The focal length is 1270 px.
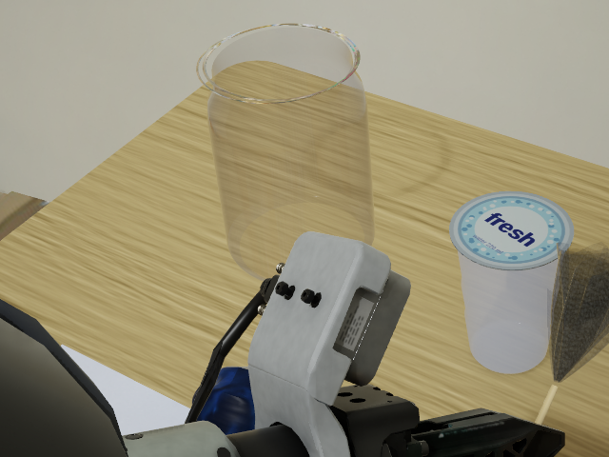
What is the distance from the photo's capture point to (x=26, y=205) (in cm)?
141.4

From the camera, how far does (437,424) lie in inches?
18.93

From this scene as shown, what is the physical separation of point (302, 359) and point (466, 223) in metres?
0.325

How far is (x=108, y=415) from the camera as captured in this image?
130 mm

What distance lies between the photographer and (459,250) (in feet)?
2.355

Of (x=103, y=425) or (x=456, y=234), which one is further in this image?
(x=456, y=234)

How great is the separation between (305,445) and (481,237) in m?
0.314

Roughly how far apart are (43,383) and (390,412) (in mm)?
332

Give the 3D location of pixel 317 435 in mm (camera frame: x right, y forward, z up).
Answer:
(4, 427, -70)

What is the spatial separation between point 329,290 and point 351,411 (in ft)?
0.145

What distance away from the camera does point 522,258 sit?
27.88 inches

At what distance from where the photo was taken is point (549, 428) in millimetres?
491

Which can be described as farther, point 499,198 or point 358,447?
point 499,198

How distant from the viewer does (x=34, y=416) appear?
11.5 cm

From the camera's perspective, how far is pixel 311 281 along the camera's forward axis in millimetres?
446

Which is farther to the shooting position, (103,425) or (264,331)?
(264,331)

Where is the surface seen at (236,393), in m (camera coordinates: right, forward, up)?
(-0.036, 0.677, -0.088)

